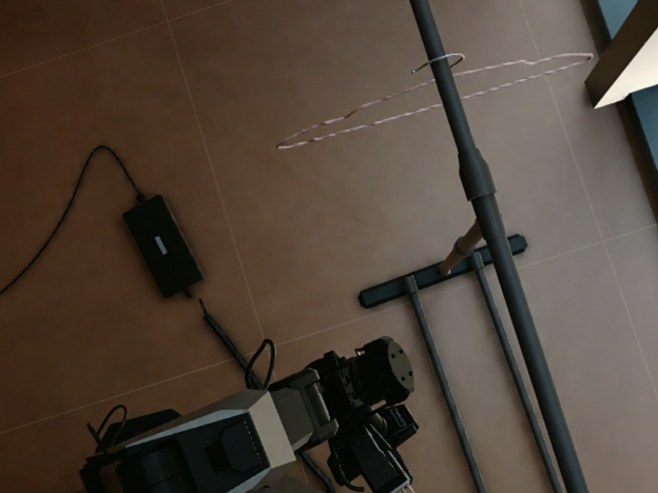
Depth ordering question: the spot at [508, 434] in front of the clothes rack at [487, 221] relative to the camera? no
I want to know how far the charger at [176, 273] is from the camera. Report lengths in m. 2.10
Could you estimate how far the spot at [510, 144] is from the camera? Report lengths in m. 2.08
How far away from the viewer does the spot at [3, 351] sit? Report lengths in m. 2.16
